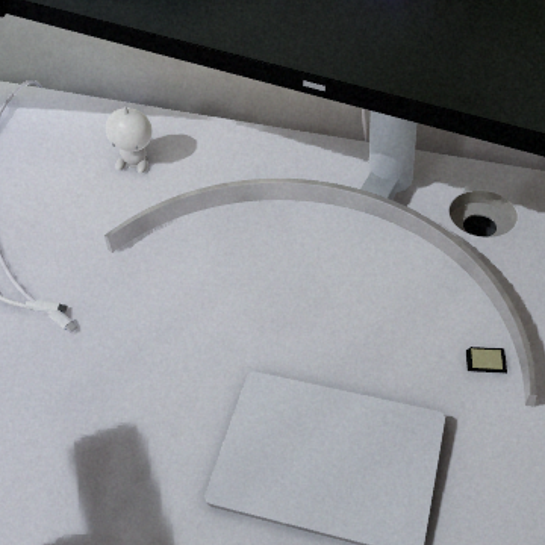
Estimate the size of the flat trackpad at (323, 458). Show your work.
Real span ~ 16.0 cm
Edges: (227, 434), (434, 487)
Span in the image = sqrt((434 - 227)**2 + (487 - 434)**2) = 214 px
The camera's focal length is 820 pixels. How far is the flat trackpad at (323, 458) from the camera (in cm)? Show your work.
Depth = focal length * real span / span in the image = 820 * 16.0 / 214 = 61.3 cm
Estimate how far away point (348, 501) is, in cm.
59.2
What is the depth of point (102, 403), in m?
0.67
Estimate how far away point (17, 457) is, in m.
0.64
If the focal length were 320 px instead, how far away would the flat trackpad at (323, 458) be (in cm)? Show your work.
Depth = focal length * real span / span in the image = 320 * 16.0 / 214 = 23.9 cm
